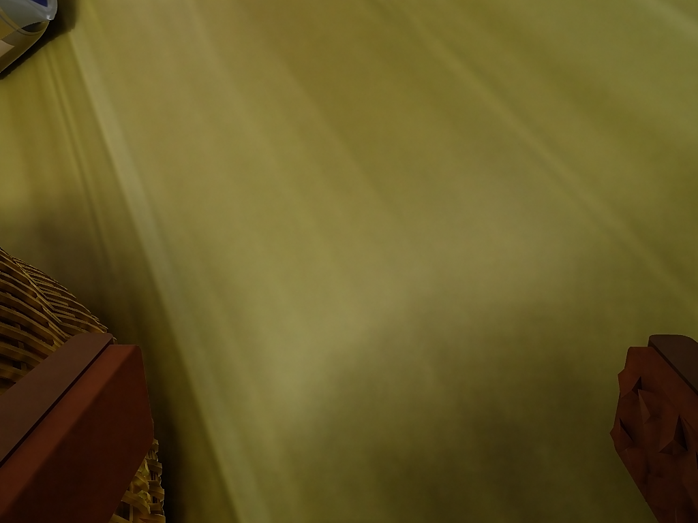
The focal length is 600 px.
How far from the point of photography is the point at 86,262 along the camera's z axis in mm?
227

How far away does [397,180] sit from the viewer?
0.565 ft

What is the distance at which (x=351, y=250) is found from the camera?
17.1cm

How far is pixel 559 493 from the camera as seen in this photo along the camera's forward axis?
12.4 cm

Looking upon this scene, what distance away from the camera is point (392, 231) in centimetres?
16.7

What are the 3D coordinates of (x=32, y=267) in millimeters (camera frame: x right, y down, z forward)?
(-102, 2, 192)

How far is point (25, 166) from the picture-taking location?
27.5 cm

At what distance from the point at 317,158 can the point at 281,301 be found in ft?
0.157

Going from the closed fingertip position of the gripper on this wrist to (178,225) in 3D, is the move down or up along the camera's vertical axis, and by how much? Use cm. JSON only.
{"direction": "up", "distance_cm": 2.7}

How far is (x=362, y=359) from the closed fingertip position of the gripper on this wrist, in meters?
0.094

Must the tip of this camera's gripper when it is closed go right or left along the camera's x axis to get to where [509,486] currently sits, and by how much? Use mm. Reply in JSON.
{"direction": "right", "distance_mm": 32}

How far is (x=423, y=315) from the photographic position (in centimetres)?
15.3

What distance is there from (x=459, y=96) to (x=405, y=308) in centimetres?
6.5

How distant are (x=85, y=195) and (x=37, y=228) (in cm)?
2.8

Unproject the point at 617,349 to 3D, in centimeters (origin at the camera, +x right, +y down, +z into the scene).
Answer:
(5.8, 1.9, 12.9)

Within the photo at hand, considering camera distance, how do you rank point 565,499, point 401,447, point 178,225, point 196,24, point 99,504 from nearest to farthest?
point 99,504, point 565,499, point 401,447, point 178,225, point 196,24

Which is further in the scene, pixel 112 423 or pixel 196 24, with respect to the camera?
pixel 196 24

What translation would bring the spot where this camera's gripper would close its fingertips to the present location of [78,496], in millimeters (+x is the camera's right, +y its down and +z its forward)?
(-25, 5, -14)

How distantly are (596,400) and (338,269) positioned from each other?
2.99 inches

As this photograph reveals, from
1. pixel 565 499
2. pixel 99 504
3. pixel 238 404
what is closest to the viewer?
pixel 99 504

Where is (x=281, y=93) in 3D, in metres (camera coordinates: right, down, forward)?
(-0.024, -0.059, 0.209)

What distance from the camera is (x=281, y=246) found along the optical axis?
18.4cm

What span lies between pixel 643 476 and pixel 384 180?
5.03 inches

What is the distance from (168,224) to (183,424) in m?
0.073

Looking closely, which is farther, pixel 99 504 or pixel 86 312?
pixel 86 312

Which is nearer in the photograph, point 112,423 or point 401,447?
point 112,423

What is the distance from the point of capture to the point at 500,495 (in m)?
0.129
